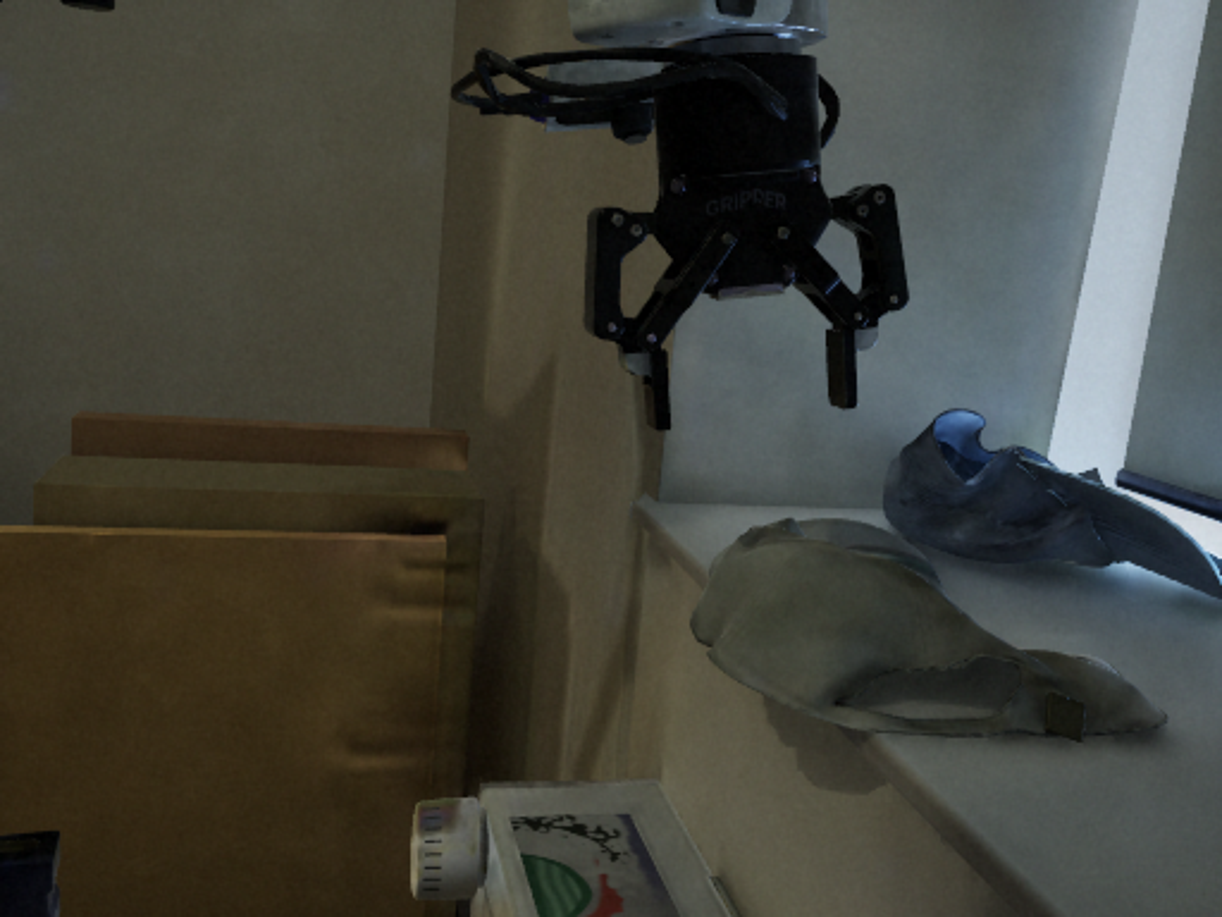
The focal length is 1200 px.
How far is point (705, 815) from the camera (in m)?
0.720
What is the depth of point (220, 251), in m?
2.352
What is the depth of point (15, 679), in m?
1.105
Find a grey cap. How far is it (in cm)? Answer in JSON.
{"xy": [869, 598], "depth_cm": 51.7}
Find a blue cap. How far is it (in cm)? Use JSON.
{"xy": [929, 476], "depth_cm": 74.7}
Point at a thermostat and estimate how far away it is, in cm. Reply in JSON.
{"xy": [464, 846], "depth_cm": 72.3}
